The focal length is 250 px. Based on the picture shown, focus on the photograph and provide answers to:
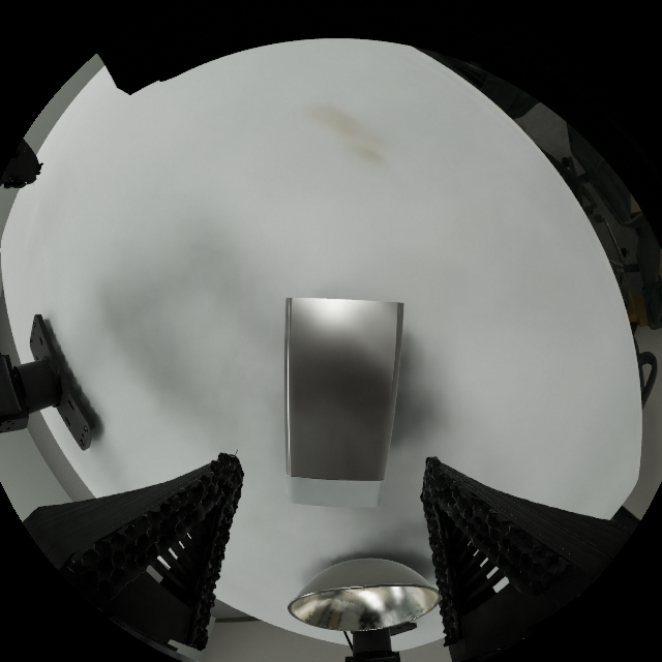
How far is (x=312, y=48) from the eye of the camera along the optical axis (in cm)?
15.0

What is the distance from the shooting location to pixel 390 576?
0.152 meters

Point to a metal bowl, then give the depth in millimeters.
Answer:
(385, 593), 198 millimeters

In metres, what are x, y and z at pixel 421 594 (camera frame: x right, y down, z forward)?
(0.111, 0.322, 0.169)

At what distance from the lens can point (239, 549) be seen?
0.684 ft

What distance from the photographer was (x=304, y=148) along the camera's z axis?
0.166 m

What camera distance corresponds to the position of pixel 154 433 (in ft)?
0.645

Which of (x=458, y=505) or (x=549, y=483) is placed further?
(x=549, y=483)

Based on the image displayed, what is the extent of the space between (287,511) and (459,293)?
0.249 metres

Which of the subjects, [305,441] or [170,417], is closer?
[305,441]

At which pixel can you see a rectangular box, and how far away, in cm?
[333, 497], 12.8 cm

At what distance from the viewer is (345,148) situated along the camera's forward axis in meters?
0.165

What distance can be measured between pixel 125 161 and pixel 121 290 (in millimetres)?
158

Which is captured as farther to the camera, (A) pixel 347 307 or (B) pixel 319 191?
(B) pixel 319 191

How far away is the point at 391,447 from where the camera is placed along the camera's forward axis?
0.609ft

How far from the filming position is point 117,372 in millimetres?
193

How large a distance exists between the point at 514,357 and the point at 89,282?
17.25 inches

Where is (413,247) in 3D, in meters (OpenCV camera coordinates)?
(0.061, -0.061, 0.171)

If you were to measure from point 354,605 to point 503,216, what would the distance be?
486 mm
